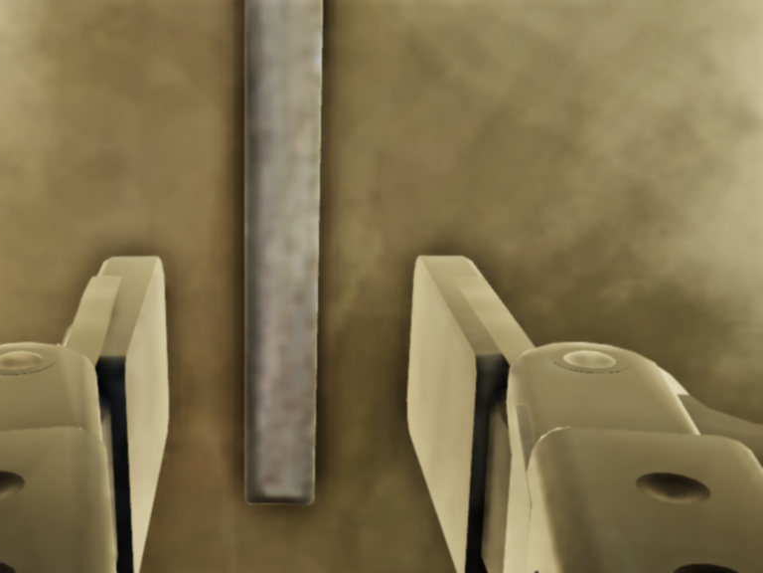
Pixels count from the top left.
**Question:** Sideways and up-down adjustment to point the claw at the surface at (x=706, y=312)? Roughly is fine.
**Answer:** Right 5 cm / up 0 cm.

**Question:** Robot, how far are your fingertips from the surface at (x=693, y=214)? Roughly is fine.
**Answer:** 5 cm.

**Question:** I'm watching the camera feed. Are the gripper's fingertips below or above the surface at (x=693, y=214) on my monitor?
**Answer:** Below.

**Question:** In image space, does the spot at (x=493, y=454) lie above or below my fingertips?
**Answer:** Below.

